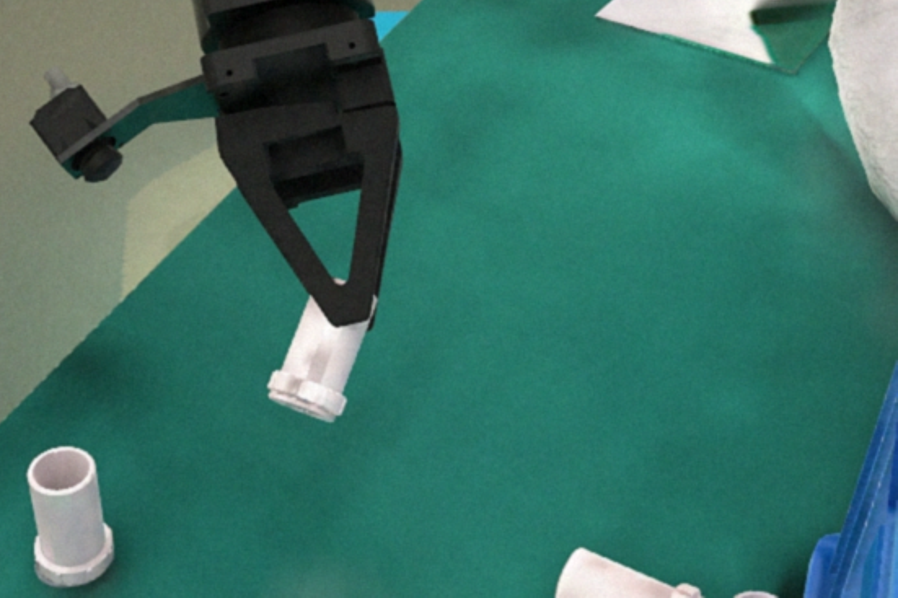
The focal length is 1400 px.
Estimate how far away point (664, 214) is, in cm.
74.4
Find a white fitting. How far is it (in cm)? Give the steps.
Position in the image: (308, 373)
Edge pixels: (293, 339), (355, 360)
Span in pixels = √((355 − 293)² + (360 − 339)²) = 65 px
Real span ≈ 2.4 cm
Distance from the camera = focal length × real span ÷ span in pixels = 1400 × 2.4 ÷ 65 = 51.7 cm
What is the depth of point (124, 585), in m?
0.540
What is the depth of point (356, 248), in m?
0.520
